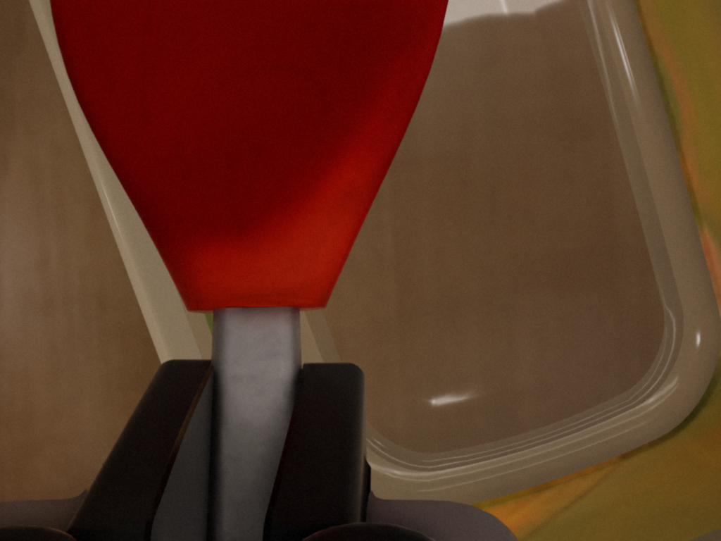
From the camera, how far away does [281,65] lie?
0.320 ft

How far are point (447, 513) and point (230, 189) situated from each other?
0.146 feet

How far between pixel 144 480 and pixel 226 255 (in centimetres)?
3.1

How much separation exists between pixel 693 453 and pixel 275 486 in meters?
0.14

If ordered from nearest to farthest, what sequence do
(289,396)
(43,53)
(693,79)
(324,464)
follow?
1. (324,464)
2. (289,396)
3. (693,79)
4. (43,53)

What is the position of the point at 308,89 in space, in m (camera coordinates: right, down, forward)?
(-0.006, -0.021, 0.096)

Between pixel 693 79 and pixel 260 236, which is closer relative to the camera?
pixel 260 236

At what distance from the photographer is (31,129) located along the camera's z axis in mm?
212

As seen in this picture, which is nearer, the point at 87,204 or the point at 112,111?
the point at 112,111

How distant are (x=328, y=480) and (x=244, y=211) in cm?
3.7

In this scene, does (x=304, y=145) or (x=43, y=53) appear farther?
(x=43, y=53)

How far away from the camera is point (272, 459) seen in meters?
0.09

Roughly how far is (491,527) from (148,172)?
0.06 m

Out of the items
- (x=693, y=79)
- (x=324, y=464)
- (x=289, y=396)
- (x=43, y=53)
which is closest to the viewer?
(x=324, y=464)

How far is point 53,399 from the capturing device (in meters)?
0.22

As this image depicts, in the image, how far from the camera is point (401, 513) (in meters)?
0.07

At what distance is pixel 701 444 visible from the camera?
18.4 cm

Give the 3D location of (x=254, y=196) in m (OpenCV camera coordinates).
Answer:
(-0.012, -0.008, 0.094)

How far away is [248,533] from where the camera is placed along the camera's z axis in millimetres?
88

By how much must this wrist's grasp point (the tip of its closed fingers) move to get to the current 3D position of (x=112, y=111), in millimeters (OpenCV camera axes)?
(-18, -39, 2)

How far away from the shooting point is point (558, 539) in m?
0.17

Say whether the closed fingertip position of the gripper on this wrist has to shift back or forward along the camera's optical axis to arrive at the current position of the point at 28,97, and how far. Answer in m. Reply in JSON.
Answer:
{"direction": "forward", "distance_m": 0.113}

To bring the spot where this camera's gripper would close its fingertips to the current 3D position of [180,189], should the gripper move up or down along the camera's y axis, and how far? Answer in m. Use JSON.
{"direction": "up", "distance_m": 0.030}

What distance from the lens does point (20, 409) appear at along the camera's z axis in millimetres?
218

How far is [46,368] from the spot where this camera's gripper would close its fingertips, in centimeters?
13.7

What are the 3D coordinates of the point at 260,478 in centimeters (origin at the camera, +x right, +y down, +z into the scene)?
(-1.0, 2.2, 8.9)

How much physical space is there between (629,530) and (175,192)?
11.8 cm
